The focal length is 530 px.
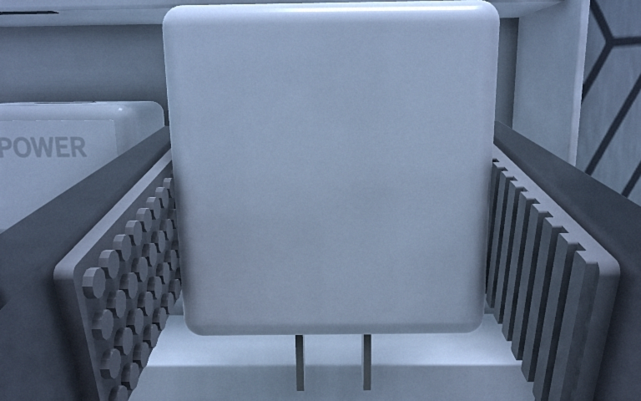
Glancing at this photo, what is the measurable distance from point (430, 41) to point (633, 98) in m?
0.099

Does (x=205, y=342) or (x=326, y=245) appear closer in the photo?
(x=326, y=245)

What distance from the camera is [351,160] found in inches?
3.11

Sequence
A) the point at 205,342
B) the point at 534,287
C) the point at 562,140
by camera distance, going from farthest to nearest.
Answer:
the point at 205,342 > the point at 562,140 > the point at 534,287

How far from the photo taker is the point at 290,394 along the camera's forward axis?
13.1 centimetres

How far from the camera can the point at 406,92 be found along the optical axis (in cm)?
7.7

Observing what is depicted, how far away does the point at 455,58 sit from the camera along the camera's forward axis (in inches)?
2.98

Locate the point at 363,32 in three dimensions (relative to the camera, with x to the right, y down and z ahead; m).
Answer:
(0.006, -0.024, 0.075)

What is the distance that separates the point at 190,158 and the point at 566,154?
7.8cm

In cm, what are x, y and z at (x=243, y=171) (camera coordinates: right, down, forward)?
(-1.2, -0.4, 7.9)

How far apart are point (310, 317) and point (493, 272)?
0.029 meters

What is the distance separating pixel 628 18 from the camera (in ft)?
0.462

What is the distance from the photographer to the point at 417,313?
8.4 cm

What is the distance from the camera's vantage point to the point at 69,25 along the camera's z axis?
0.141 metres

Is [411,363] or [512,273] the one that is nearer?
[512,273]

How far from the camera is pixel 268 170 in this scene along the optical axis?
3.13 inches

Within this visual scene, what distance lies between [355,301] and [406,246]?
0.039 ft
